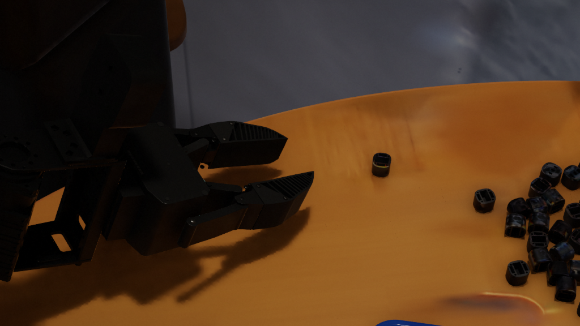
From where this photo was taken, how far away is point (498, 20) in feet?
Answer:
7.1 feet.
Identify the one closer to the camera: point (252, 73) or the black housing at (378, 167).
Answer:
The black housing at (378, 167).
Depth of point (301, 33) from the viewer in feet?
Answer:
7.0 feet.
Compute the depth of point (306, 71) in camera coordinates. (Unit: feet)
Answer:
6.8 feet.
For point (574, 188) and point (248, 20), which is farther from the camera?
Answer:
Point (248, 20).
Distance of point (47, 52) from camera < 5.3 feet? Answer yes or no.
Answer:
Yes.
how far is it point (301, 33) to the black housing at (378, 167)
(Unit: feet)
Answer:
4.0 feet.
